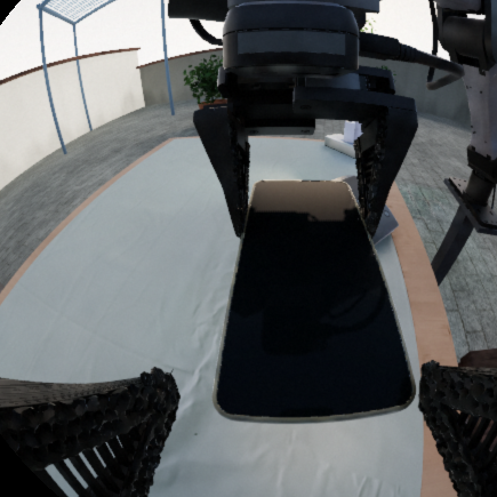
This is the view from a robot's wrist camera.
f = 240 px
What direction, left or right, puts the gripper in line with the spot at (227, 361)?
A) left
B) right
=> A
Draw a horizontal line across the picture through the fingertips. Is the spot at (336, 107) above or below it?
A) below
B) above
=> B
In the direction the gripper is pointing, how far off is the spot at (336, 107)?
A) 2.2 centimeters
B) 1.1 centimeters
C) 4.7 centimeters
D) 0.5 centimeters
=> C
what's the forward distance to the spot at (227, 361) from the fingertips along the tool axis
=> 1.3 centimeters.
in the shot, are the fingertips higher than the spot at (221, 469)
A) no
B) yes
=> B
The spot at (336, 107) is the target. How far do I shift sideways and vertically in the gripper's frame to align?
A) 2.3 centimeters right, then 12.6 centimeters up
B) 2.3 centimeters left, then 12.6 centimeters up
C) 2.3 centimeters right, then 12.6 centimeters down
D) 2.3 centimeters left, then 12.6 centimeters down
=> A
